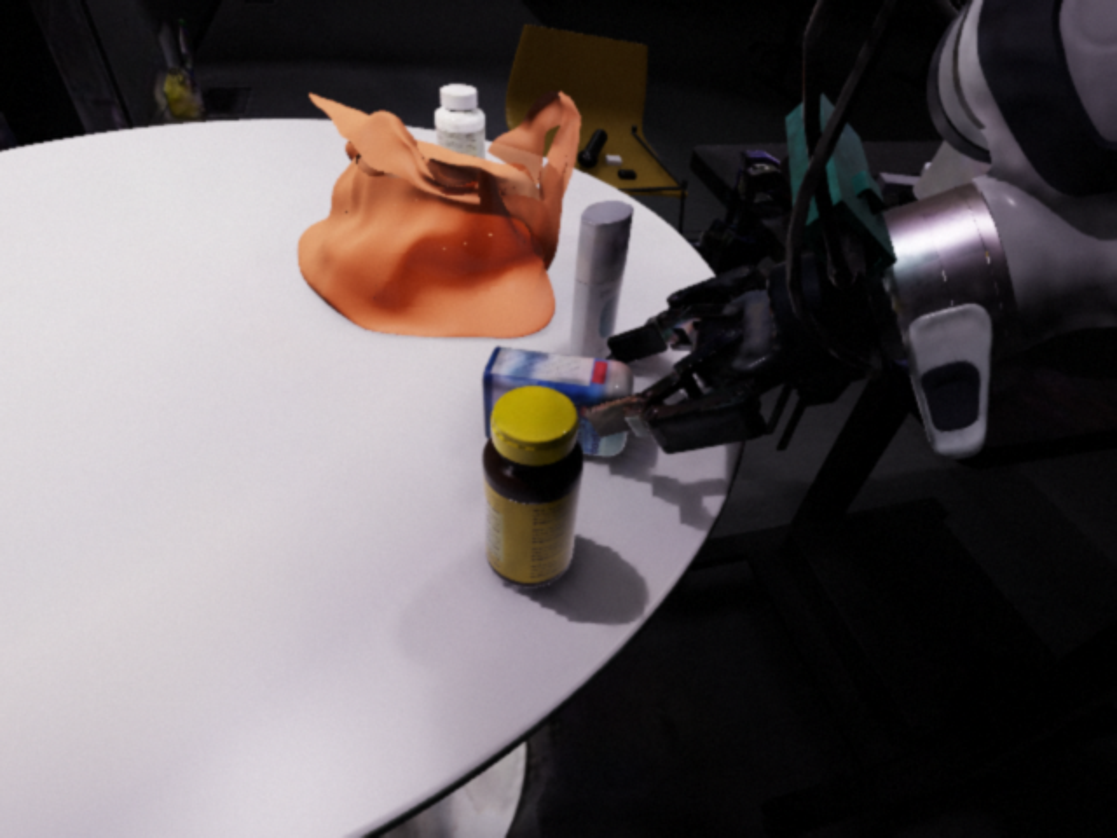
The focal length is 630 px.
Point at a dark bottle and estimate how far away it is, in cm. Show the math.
Location: (541, 550)
Edge pixels: (483, 509), (577, 515)
Apparent span = sqrt((577 - 483)^2 + (515 - 509)^2) = 94 px
Physical span: about 4.7 cm
Distance from the camera = focal length * physical span / apparent span = 630 * 4.7 / 94 = 31.5 cm
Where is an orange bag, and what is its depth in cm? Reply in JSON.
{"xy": [438, 240], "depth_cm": 47.0}
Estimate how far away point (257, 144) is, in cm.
79.4
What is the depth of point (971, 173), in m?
0.623
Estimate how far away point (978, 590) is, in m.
1.333
